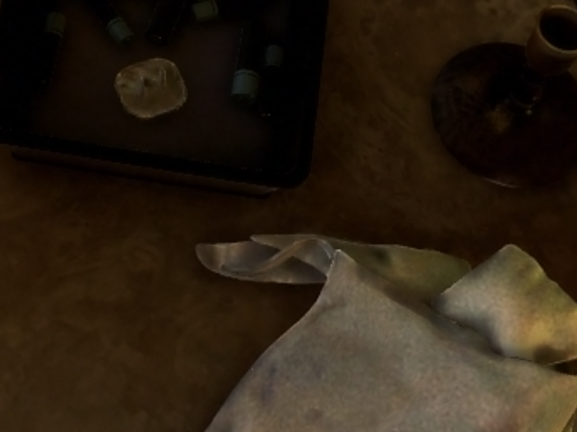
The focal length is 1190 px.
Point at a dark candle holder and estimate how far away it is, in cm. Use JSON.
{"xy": [517, 94], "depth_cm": 65.3}
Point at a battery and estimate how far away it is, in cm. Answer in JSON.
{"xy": [165, 24], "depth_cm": 66.4}
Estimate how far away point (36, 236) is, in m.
0.61
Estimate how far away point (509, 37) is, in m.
0.71
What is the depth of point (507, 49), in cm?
69.5
